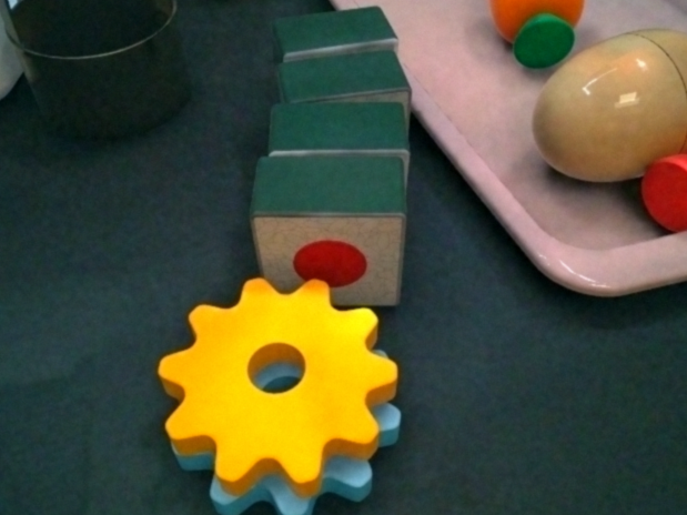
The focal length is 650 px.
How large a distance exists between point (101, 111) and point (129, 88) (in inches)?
0.50

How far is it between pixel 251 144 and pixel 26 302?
0.287 ft

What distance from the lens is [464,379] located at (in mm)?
165

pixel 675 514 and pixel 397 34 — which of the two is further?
pixel 397 34

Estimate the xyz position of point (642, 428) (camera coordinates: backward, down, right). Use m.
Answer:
(-0.156, 0.041, 0.072)

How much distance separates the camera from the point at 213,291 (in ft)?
0.600

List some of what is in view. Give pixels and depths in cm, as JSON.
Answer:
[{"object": "toy gear", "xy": [340, 472], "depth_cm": 13.9}, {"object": "toy block", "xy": [293, 243], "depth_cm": 15.8}, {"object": "yellow toy", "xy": [244, 444], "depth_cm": 13.3}]

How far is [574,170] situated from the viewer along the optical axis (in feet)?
0.624

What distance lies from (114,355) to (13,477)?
36 mm

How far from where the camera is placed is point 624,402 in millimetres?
160

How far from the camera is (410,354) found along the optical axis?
16.9 centimetres

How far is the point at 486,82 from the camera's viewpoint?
0.795ft

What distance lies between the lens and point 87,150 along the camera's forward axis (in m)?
0.222

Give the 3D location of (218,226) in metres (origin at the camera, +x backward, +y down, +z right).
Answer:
(-0.199, -0.009, -0.038)

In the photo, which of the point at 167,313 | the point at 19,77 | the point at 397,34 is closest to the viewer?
the point at 167,313

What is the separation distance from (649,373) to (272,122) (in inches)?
4.62

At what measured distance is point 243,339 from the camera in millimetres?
150

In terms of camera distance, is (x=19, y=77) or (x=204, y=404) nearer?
(x=204, y=404)
